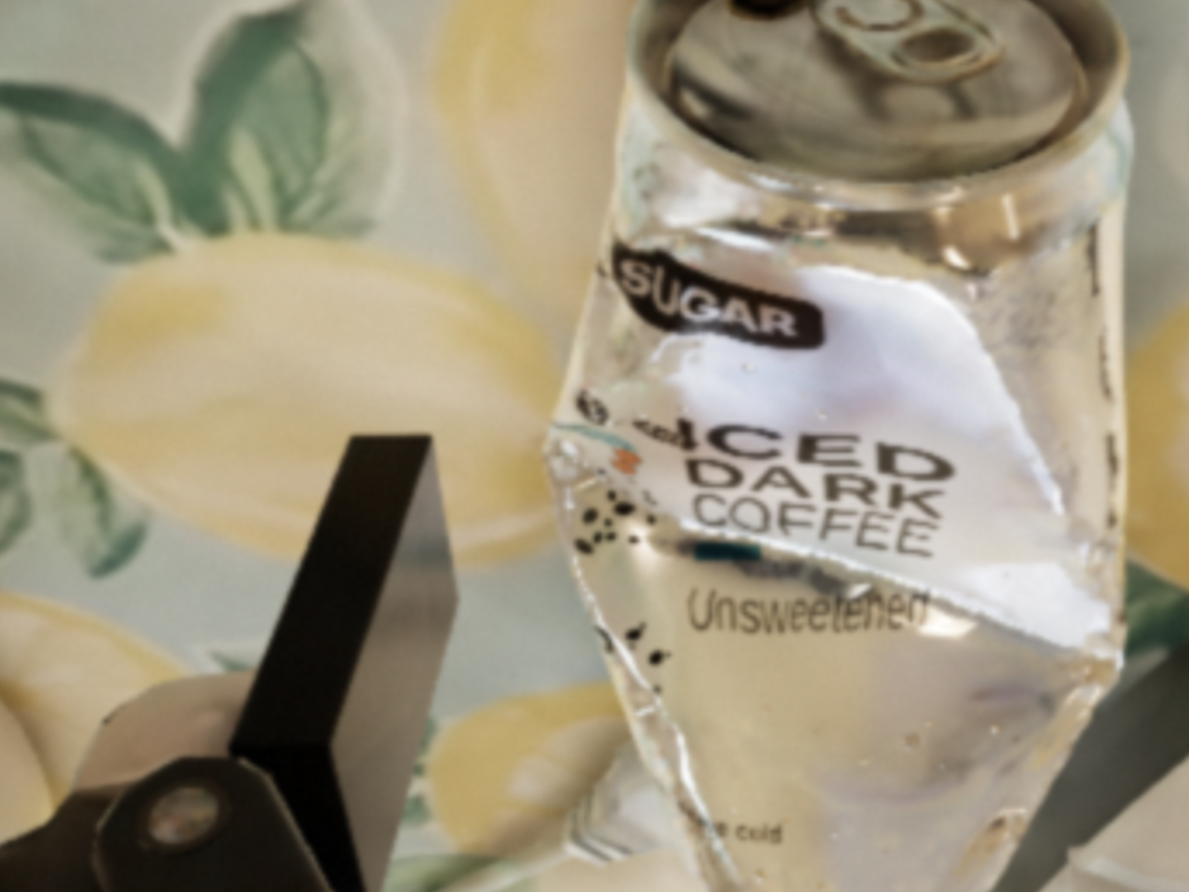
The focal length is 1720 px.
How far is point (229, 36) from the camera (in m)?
0.22
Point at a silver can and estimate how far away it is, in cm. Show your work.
Position in the image: (841, 551)
Opposite edges: (549, 425), (1126, 434)
Span in pixels = √((1126 − 549)² + (434 − 425)²) = 577 px
Real span ≈ 7.2 cm
Distance = focal length × real span / span in pixels = 1720 × 7.2 / 577 = 21.5 cm
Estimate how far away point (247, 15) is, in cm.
21.7
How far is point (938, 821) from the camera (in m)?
0.25
